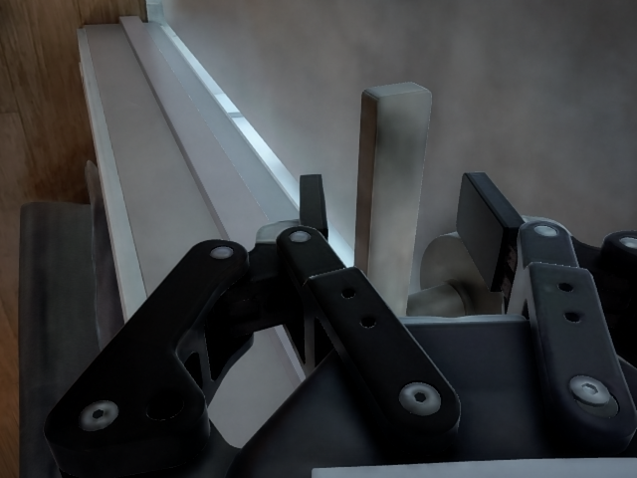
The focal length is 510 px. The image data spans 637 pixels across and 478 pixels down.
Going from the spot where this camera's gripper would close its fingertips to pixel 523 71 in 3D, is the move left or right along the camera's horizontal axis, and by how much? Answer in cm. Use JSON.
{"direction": "right", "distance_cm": 5.2}

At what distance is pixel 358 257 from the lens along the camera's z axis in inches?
8.04

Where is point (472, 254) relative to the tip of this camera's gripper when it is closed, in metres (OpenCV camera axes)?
(0.024, 0.018, -0.013)

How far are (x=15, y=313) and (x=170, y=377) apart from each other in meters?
1.318

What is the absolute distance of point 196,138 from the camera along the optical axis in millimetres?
510

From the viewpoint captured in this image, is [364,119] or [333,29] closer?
[364,119]

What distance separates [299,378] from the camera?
0.872 ft

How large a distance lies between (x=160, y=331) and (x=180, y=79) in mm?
670

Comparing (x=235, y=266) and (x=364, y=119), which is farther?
(x=364, y=119)

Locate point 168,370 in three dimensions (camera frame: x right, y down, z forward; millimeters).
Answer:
(-25, 22, 86)

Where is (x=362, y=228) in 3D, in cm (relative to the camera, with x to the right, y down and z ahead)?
(1.7, -0.4, 19.5)

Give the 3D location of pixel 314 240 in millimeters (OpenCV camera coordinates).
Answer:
(-1, 0, 121)

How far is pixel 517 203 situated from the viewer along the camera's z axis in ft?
0.684

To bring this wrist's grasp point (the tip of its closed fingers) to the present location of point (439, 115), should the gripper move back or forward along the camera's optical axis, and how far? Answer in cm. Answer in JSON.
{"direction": "forward", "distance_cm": 7.2}

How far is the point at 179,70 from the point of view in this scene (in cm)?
73.5

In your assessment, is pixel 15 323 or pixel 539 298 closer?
pixel 539 298

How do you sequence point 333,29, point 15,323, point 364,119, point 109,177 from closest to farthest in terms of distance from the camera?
point 364,119 → point 333,29 → point 109,177 → point 15,323

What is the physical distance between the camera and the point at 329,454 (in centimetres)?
7.5

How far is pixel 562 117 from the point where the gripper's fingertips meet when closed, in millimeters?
68

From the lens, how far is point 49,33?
0.927 meters

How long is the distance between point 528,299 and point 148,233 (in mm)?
337

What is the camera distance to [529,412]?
0.265 feet

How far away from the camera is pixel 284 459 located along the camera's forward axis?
74mm

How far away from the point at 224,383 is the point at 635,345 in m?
0.206

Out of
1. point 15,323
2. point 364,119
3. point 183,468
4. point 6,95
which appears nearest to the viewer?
point 183,468

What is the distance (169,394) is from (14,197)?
1.153 m

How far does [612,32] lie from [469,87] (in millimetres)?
70
